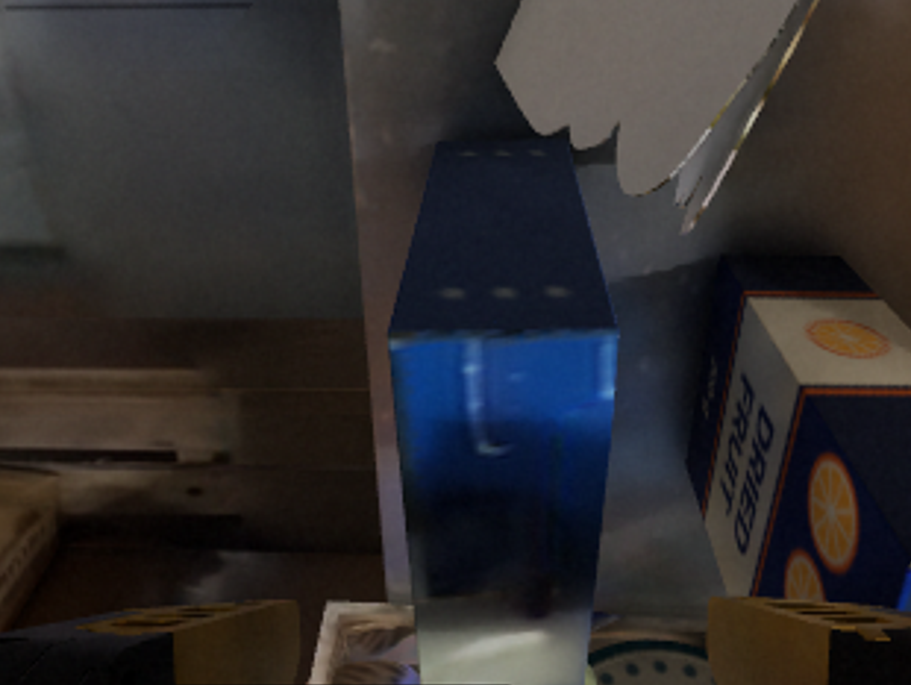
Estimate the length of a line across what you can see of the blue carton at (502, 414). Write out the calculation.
Actual size: about 4.9 cm
Opposite edges: (394, 414), (611, 414)
Apparent size = 611 - 394 = 217 px
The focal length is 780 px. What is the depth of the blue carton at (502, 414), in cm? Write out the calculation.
Distance = focal length * actual size / apparent size = 780 * 4.9 / 217 = 17.6 cm
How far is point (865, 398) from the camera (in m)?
0.23
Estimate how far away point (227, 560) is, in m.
0.64
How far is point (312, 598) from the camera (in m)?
0.61
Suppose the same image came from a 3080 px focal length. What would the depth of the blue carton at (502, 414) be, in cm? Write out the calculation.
Distance = focal length * actual size / apparent size = 3080 * 4.9 / 217 = 69.5 cm
